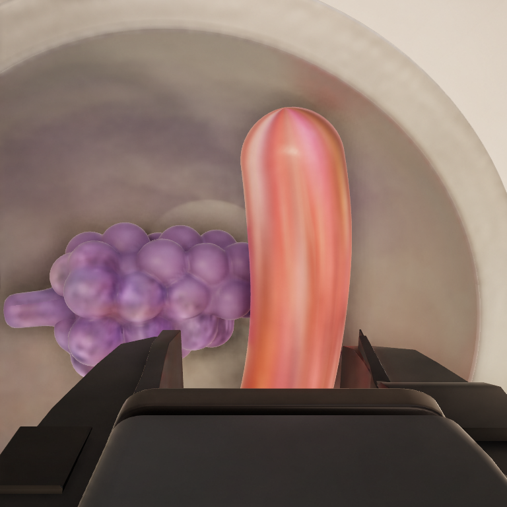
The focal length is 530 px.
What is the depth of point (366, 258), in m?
0.161
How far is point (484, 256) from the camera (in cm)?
11.6
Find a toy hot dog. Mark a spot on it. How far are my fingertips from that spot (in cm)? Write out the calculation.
Where the fingertips would meet: pixel (264, 374), depth ≈ 11.5 cm
Toy hot dog: pixel (309, 270), depth ≈ 12.5 cm
Ahead = object depth - fingertip depth = 12.5 - 11.5 = 1.0 cm
Right of the fingertips ≈ 1.1 cm
Down from the fingertips ≈ -2.2 cm
Straight-line distance = sqrt(ahead^2 + right^2 + down^2) = sqrt(1.0^2 + 1.1^2 + (-2.2)^2) = 2.7 cm
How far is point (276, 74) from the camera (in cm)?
12.2
